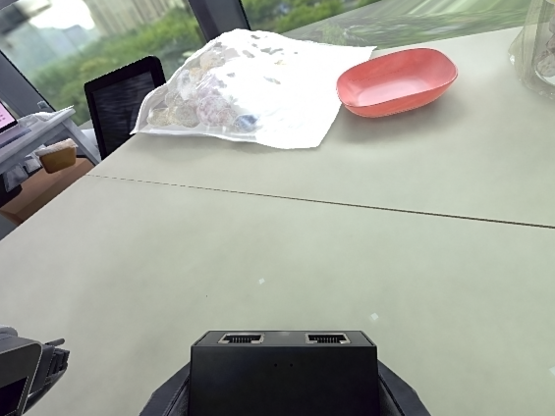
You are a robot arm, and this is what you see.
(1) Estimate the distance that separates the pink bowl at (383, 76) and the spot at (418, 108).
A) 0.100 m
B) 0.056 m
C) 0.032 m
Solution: A
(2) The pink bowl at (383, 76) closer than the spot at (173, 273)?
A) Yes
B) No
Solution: B
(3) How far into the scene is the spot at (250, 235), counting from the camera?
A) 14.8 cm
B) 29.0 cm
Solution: B
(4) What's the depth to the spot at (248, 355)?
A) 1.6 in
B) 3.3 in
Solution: B
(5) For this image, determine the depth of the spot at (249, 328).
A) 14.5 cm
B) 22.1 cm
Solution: B
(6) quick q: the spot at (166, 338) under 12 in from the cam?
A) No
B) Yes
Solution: B
